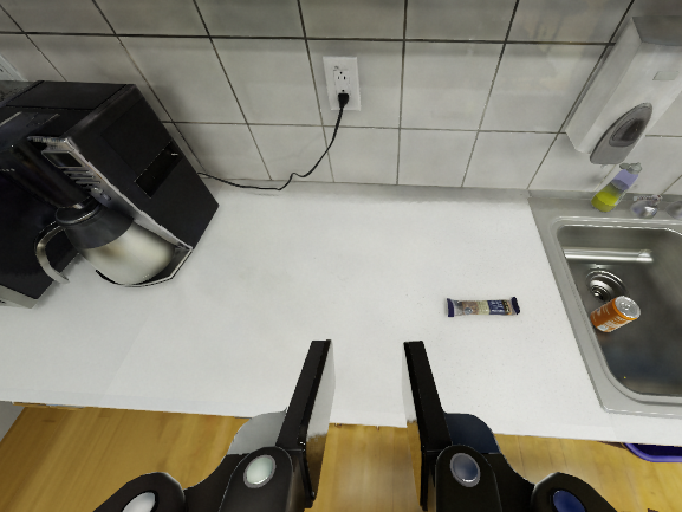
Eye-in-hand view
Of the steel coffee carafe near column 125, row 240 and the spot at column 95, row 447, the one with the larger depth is the spot at column 95, row 447.
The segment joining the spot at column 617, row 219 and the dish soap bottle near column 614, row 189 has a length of 3.8 inches.
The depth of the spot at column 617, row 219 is 26.8 inches.
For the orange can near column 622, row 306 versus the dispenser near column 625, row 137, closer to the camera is the dispenser.
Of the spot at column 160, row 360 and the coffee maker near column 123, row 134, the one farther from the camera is the spot at column 160, row 360.
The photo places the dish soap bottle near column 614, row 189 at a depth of 25.2 inches.
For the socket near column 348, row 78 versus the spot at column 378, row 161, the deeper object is the spot at column 378, row 161.
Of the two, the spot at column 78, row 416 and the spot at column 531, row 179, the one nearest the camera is the spot at column 531, row 179.
